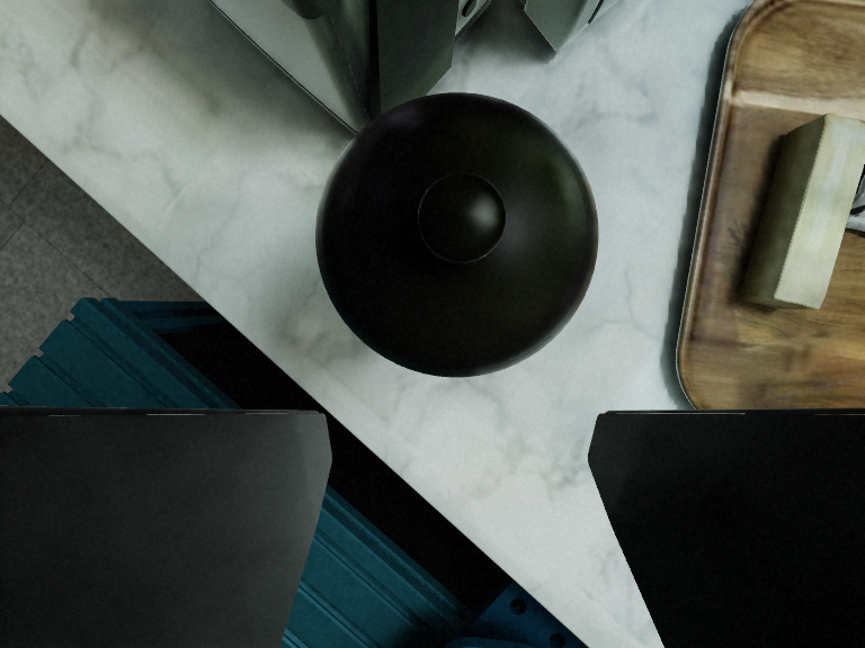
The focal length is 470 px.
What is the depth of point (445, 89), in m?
0.33
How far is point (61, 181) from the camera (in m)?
1.04
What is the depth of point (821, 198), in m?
0.29
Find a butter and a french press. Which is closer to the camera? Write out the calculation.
Butter: pixel (818, 186), depth ~ 28.7 cm
French press: pixel (435, 235), depth ~ 12.2 cm
Comparison: 12.2 < 28.7
Closer to the camera: french press
